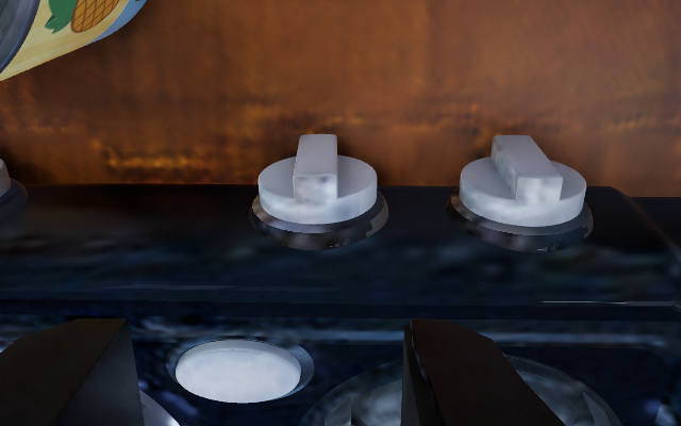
1. Ignore everything else; how wide is the stove knob near (306, 185)? In centimetres, please. A rough figure will do. Tell me briefly.
Probably around 3 cm.
2. Checking: how far is the stove knob near (306, 185) from my camera right now? In centimetres, please. A rough figure will do. Tell me briefly.
Roughly 12 cm.
